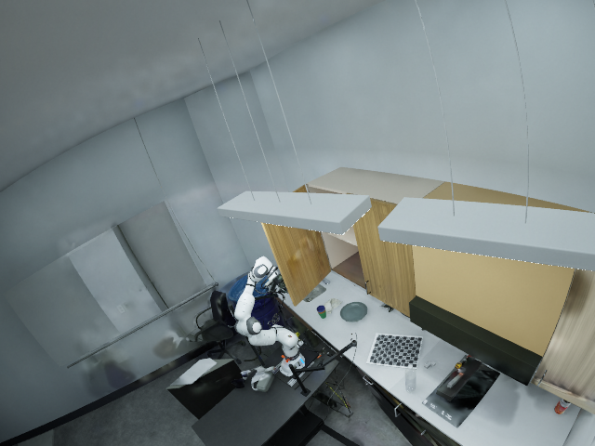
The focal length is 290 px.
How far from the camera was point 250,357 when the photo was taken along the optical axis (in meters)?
3.437

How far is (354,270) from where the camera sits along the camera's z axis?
7.254 ft

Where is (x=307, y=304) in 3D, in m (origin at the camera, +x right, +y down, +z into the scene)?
(0.096, 0.800, 2.795)

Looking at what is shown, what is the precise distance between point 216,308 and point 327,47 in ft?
10.061

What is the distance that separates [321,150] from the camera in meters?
2.283

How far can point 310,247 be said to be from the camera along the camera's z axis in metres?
2.112

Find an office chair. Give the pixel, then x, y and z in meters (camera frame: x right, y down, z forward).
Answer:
[212, 332], at (-1.057, 1.358, 3.351)

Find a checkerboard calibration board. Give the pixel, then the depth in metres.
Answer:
(391, 350), 1.980 metres

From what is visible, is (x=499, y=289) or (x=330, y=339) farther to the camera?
(x=330, y=339)

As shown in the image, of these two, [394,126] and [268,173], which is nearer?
[394,126]

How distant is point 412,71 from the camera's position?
124.8cm

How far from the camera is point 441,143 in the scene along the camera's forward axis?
1.328 meters

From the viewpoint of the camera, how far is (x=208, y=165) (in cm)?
321.1

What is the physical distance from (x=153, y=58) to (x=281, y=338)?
6.204ft

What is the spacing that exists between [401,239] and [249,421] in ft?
6.123

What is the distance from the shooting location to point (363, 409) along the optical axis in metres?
2.385

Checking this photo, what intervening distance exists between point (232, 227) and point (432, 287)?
2.661 meters

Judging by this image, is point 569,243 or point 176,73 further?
point 176,73

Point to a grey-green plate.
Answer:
(350, 308)

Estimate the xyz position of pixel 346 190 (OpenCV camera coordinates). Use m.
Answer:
(0.287, -0.188, 1.691)
